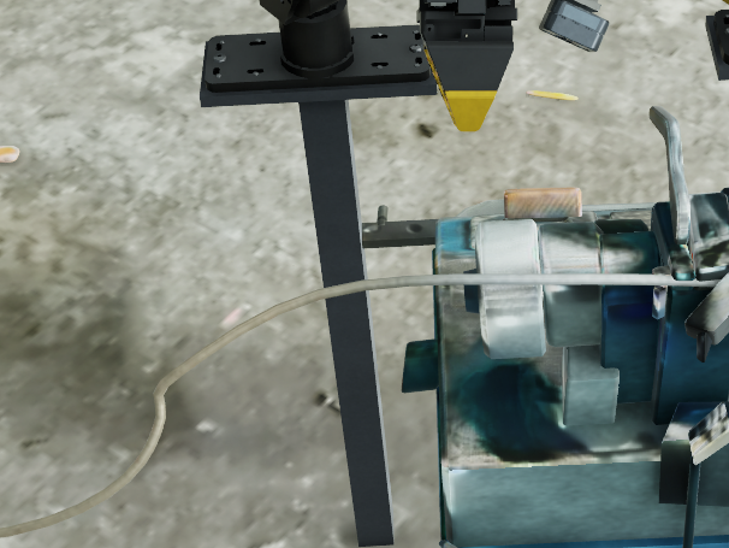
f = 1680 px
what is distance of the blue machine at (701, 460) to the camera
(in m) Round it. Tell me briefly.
Somewhere near 0.92 m.
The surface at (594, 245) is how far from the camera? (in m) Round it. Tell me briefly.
Its depth is about 0.94 m.
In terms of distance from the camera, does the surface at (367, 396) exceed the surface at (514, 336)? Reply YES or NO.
YES
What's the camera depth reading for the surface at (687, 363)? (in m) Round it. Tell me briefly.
0.95 m or so.
